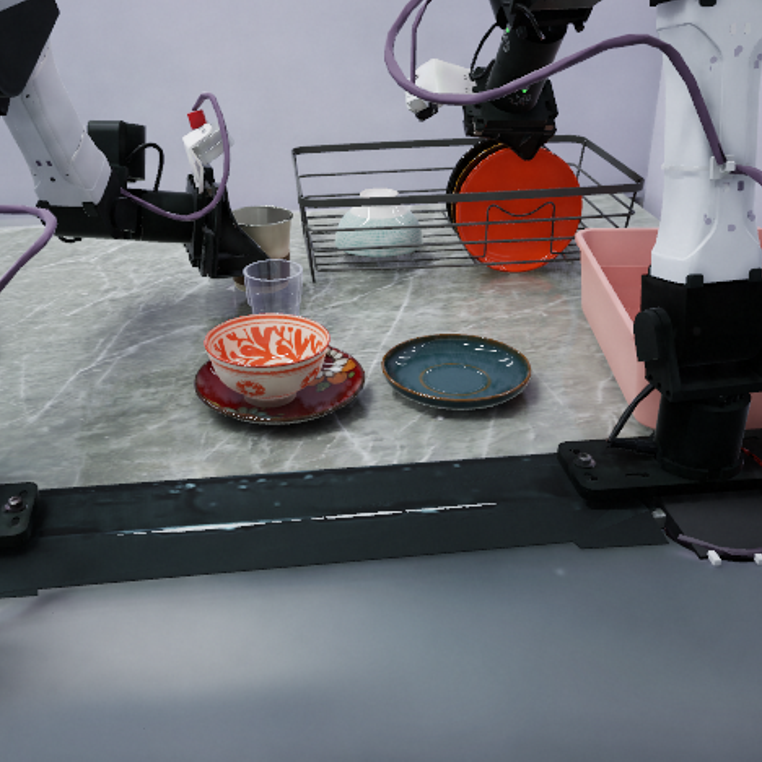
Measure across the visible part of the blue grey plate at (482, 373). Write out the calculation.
Actual size ~ 14.0 cm
Opposite edges: (382, 372), (532, 372)
Size in pixels = 532 - 382 = 150 px
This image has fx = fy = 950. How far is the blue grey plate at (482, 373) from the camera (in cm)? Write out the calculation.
Distance = focal length * actual size / size in pixels = 950 * 14.0 / 150 = 88.7 cm
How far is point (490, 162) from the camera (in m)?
1.12
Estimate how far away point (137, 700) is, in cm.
56.6
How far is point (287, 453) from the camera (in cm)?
81.3
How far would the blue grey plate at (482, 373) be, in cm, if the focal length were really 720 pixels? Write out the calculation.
Distance = focal length * actual size / size in pixels = 720 * 14.0 / 150 = 67.2 cm
